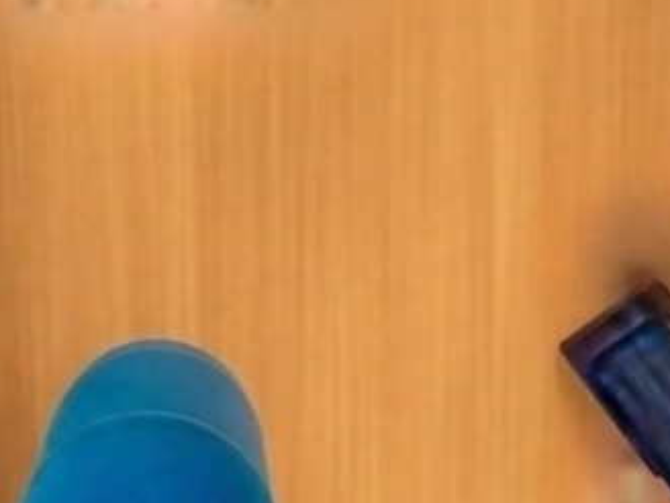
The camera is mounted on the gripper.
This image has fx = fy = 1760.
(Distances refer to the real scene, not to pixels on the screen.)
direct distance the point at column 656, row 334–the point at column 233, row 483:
0.136 metres
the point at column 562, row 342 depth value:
0.337 metres
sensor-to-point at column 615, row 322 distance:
0.332 metres
